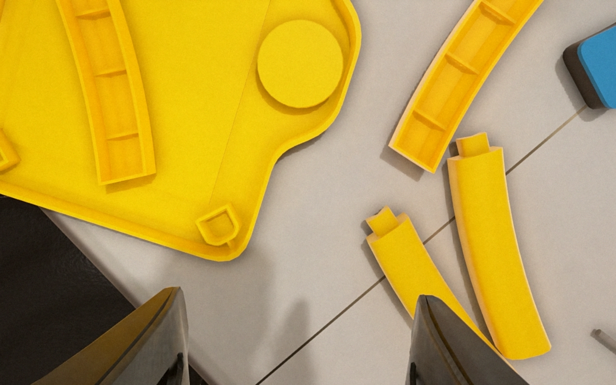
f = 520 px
Input: What's the range from the camera to the spot at pixel 169,56 (centimeters)?
Output: About 21.5 cm.
Input: what is distance of the spot at pixel 149,238 to the camera
Answer in centimeters.
Output: Close to 21.4 cm.
Input: Let me know whether the spot at pixel 480,294 is farther from the camera than 30 cm.
Output: nope
Input: Give the depth of the spot at pixel 116,195 relative to the camera. Answer in centimeters.
Output: About 22.4 cm from the camera.
Input: What depth does the camera see the spot at pixel 101,289 at (centimeters)?
Output: Close to 43.4 cm.
Input: Please tell me the depth of the spot at pixel 497,381 as seen from the camera. Answer in centimeters.
Output: I'd say 6.7 cm.
Input: The spot at pixel 74,61 is how far from the camera (centimeters)?
Output: About 21.6 cm from the camera.
